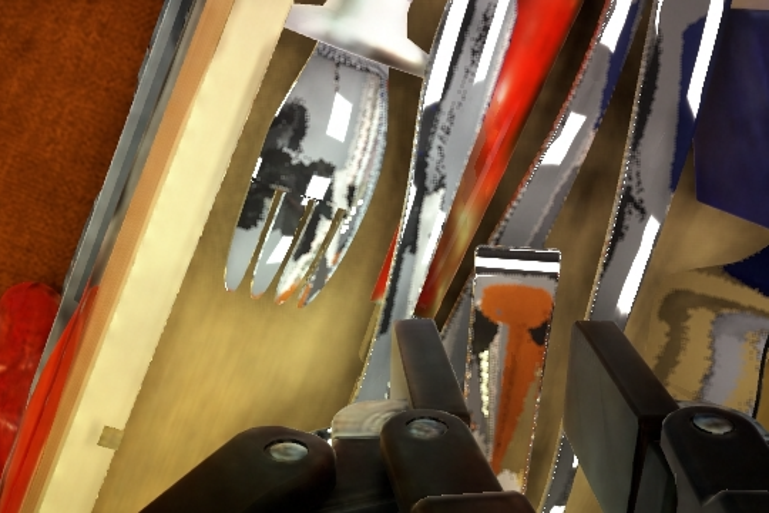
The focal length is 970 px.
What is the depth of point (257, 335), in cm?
19.9
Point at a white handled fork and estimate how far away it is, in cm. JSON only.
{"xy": [309, 163], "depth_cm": 17.6}
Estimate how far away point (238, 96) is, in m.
0.15
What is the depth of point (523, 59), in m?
0.18
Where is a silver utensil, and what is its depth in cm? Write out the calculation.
Location: (687, 59)
Endpoints: (623, 152), (683, 167)
Size in pixels = sqrt((683 - 623)^2 + (167 - 152)^2) = 62 px
Actual size: about 1.2 cm
Distance from the camera = focal length * actual size / size in pixels = 970 * 1.2 / 62 = 18.8 cm
